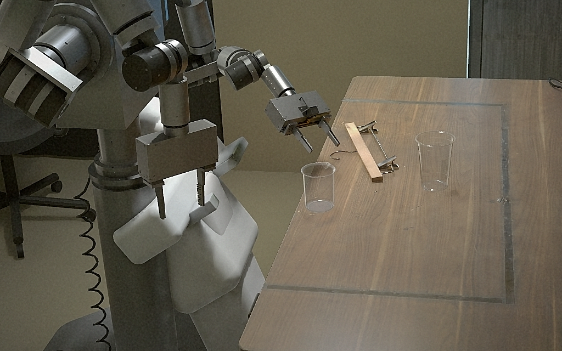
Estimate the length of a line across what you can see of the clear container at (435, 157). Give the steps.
Real size ≈ 14.5 cm
Opposite edges: (435, 130), (435, 191)
Size in the image = 191 - 130 = 61 px
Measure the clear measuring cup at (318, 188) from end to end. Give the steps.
Real size ≈ 11.8 cm
Opposite edges: (318, 162), (318, 212)
Size in the image = 212 - 162 = 50 px
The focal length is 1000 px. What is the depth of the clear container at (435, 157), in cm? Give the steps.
Distance from the camera = focal length · real size / size in the image = 1000 · 14.5 / 61 = 237.7 cm
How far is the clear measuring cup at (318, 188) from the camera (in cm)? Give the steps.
Distance from the camera = focal length · real size / size in the image = 1000 · 11.8 / 50 = 236.0 cm
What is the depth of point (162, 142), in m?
1.77
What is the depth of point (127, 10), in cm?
167.2
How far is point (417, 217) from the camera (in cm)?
223.8
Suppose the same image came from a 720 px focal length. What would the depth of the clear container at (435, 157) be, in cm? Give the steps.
Distance from the camera = focal length · real size / size in the image = 720 · 14.5 / 61 = 171.1 cm
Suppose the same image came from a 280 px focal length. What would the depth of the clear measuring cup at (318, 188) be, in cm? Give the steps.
Distance from the camera = focal length · real size / size in the image = 280 · 11.8 / 50 = 66.1 cm
